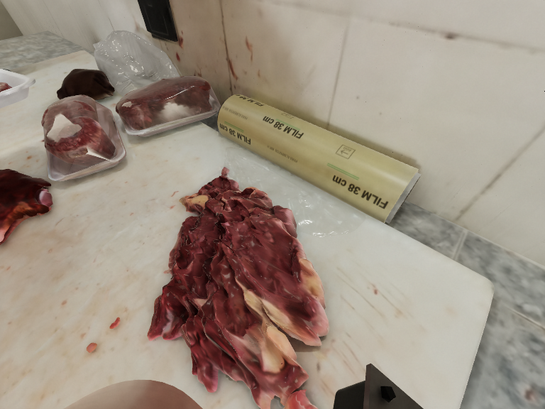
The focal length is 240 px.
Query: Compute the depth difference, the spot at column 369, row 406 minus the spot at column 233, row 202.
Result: -9.8 inches
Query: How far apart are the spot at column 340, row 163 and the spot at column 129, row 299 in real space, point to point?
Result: 13.5 inches
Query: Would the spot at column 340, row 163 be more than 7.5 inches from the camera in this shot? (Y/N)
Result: Y
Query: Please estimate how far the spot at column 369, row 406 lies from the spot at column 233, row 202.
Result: 10.5 inches
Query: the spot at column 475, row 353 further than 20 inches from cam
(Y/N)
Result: N
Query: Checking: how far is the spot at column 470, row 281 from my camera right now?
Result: 11.6 inches
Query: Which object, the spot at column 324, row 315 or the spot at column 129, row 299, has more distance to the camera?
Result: The spot at column 129, row 299
